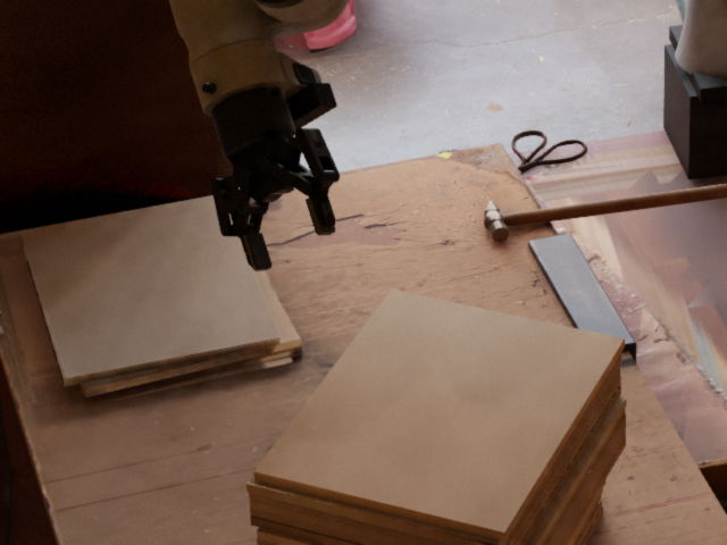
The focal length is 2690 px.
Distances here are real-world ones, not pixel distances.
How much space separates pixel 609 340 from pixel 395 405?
9.06 inches

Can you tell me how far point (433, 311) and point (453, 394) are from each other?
0.14 metres

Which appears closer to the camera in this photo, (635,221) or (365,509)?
(365,509)

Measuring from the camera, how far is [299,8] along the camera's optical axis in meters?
2.60

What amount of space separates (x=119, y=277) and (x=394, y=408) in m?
0.66

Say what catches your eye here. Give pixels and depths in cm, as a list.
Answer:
- stacked boards (274,492): 247.9 cm
- hammer (498,228): 318.8 cm
- dark metal bar (578,298): 307.9 cm
- beige wooden board (464,408): 255.1 cm

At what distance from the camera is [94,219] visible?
3.23 m

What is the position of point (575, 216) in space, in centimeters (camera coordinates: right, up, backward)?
(25.5, 6.8, -323.0)

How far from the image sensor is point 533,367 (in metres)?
2.60

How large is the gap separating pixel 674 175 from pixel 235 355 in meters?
0.81

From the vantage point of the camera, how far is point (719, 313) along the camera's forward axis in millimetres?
3270

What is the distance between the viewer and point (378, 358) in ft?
8.61

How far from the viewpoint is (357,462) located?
2490mm

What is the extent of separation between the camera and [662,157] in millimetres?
3586

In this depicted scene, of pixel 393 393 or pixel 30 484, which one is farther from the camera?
pixel 30 484

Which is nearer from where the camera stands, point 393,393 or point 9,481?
point 393,393

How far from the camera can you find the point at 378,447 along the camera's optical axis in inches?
98.70

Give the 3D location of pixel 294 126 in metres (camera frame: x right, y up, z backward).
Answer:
(-0.069, 0.147, -2.708)
